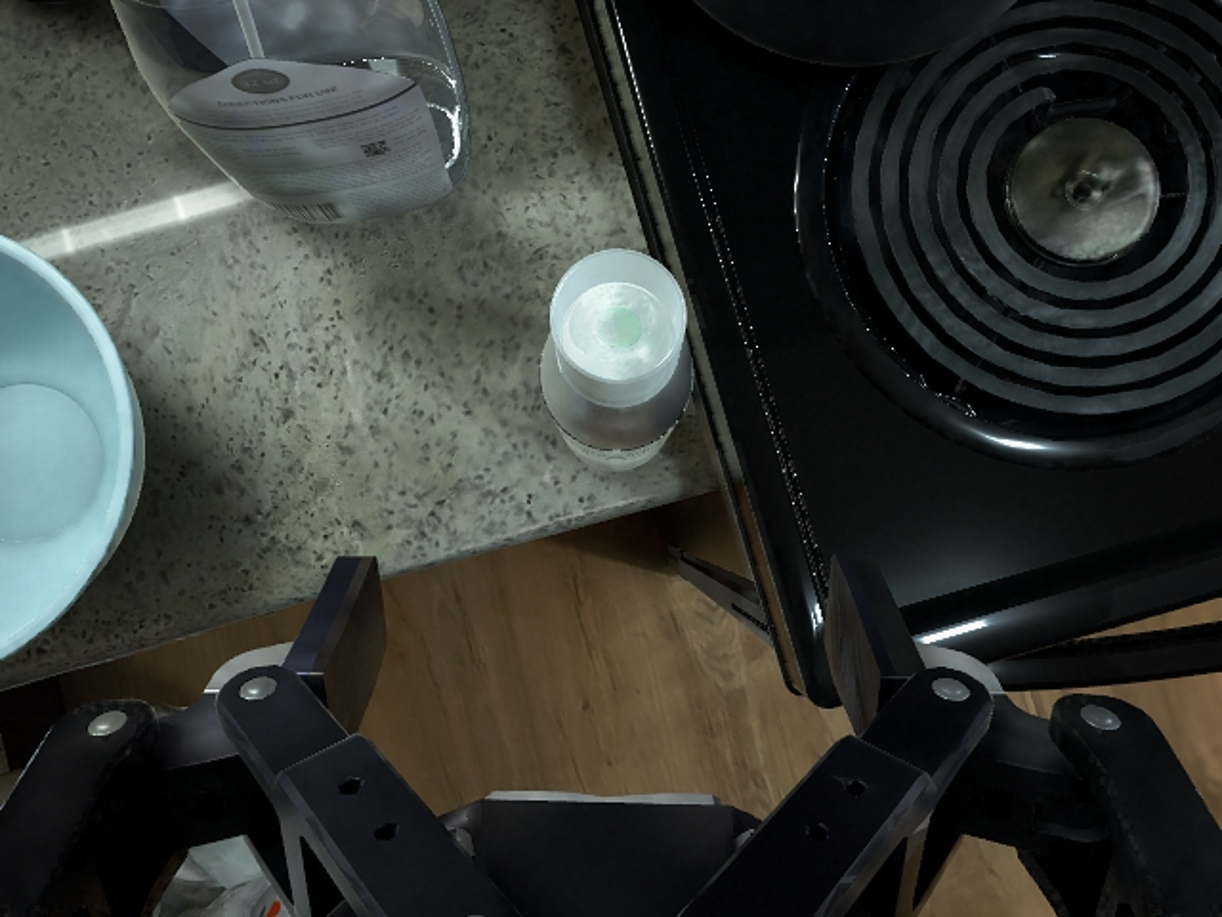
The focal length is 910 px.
Input: Determine whether the bottle cap near (608, 314) is wider than 0.02 metres.
Output: Yes
Input: Report the depth value at the bottle cap near (608, 314). Roughly is fine.
Output: 0.23 metres
